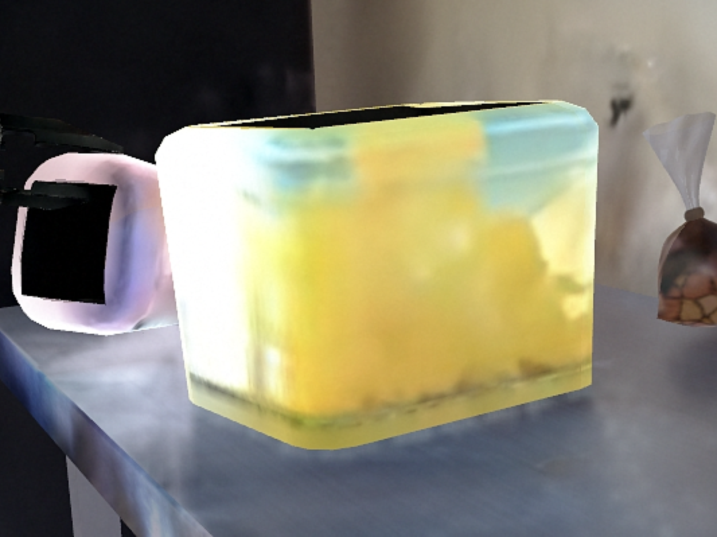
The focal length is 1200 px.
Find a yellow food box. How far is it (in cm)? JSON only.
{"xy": [389, 246], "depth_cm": 52.5}
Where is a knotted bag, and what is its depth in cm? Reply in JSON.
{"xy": [689, 288], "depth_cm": 66.8}
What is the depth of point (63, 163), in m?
0.72
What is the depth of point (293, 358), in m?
0.53
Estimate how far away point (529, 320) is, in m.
0.58
